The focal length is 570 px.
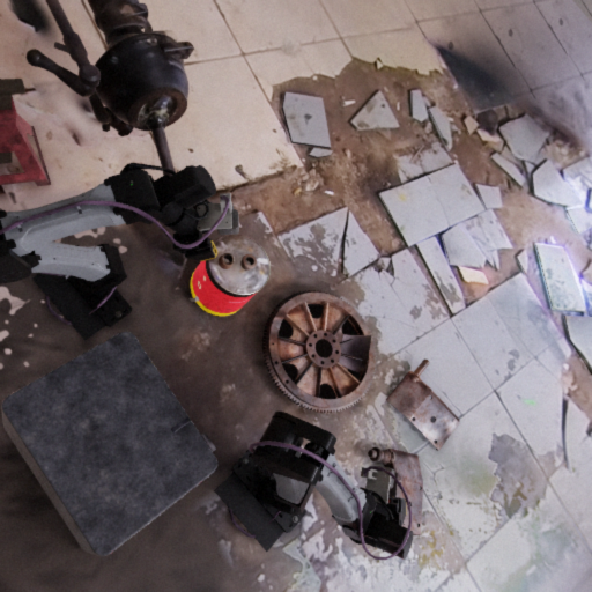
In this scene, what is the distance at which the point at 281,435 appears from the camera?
1006 mm

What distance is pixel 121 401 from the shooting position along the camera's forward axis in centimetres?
105.4

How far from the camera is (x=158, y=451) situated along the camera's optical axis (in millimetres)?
1051

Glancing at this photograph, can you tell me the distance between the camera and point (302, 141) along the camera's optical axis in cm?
172.9

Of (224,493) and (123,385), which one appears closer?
(123,385)

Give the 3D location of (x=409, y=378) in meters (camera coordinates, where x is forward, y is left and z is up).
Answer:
(1.569, -0.311, -0.226)

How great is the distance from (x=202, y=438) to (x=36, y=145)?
826 millimetres

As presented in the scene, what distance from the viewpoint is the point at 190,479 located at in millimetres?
1058

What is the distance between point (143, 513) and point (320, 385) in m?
0.60

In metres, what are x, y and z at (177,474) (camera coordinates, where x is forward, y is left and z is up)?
(1.051, 0.217, -0.327)

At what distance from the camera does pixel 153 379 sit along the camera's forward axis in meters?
1.09

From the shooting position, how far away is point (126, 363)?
108.1 cm

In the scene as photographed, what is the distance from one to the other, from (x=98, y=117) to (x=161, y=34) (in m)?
0.21

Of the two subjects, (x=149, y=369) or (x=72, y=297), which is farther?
(x=72, y=297)

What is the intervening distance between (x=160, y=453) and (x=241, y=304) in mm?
438

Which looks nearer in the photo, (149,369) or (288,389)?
(149,369)

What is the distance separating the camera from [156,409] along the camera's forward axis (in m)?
1.07

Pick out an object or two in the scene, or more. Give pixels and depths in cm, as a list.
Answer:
- grey broken tile [306,119]: 176.7 cm
- red jack stand [24,155]: 127.0 cm
- axle housing [141,75]: 113.1 cm
- rusty metal bracket [407,404]: 154.5 cm
- rusty brown toothed flywheel [295,372]: 146.0 cm
